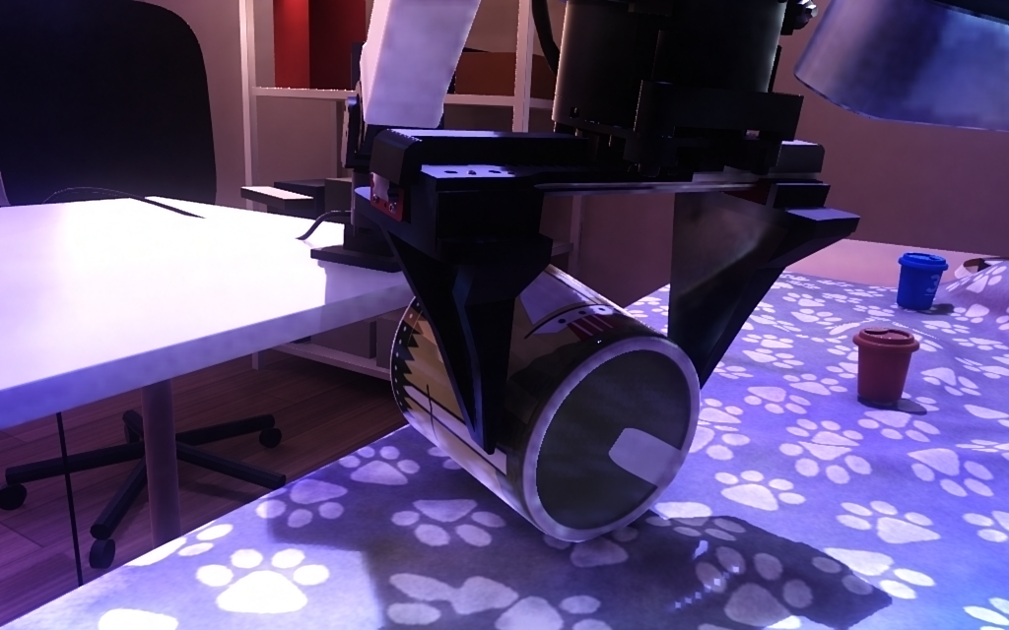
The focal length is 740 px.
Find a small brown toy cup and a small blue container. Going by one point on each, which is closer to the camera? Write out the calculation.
Small brown toy cup: at (878, 367), depth ≈ 40.5 cm
Small blue container: at (915, 276), depth ≈ 62.9 cm
Compare the depths: 40.5 < 62.9
Answer: small brown toy cup
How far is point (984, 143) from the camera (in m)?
1.763
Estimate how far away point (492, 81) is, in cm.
199.2
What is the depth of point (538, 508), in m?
0.234
